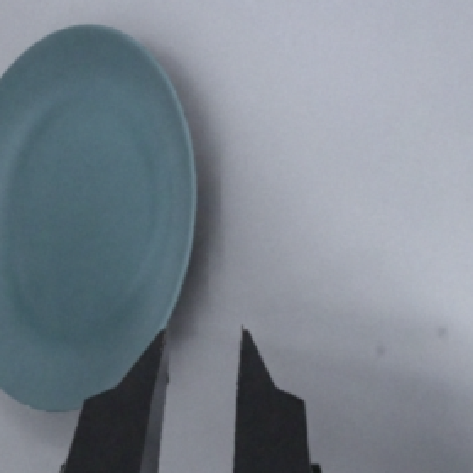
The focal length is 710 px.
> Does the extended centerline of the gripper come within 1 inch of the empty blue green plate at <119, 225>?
no
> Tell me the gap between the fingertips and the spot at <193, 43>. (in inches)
7.4 inches
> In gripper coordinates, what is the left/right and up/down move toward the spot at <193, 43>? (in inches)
left: 0.5 inches, up: 1.1 inches
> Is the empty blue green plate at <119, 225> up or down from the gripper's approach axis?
down
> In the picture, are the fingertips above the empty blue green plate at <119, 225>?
no
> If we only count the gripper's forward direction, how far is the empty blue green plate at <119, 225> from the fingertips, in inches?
6.3 inches
